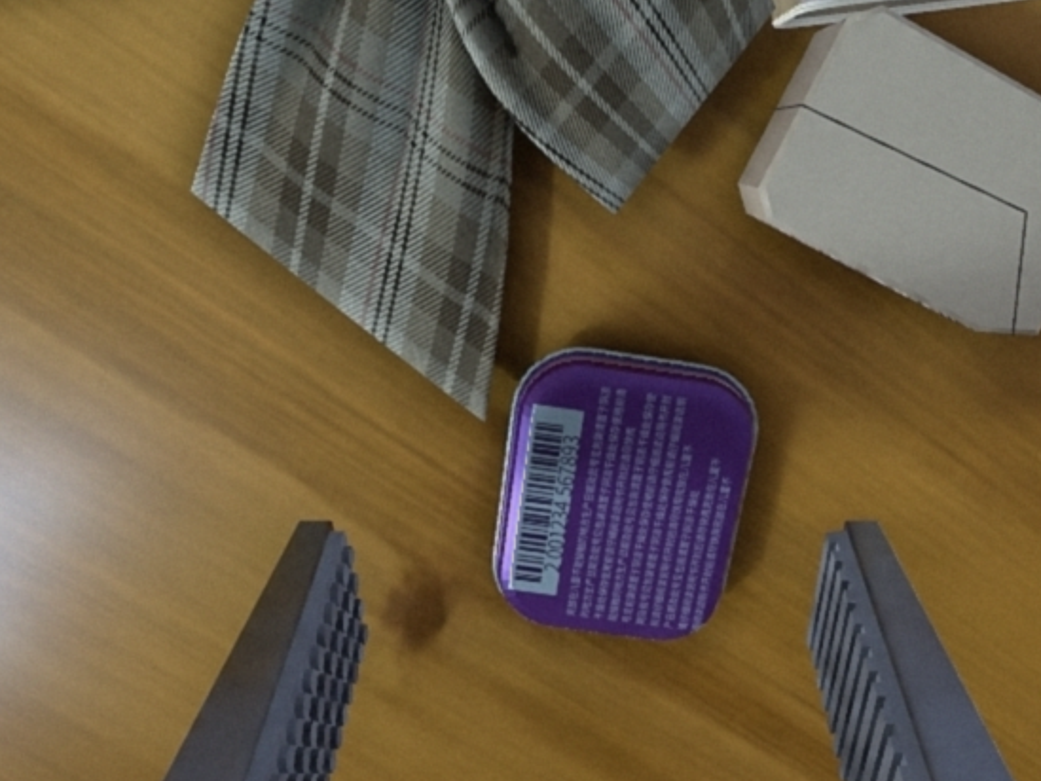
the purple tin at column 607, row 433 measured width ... 4.7 centimeters.
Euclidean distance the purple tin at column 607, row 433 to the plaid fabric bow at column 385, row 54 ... 7.5 centimeters.
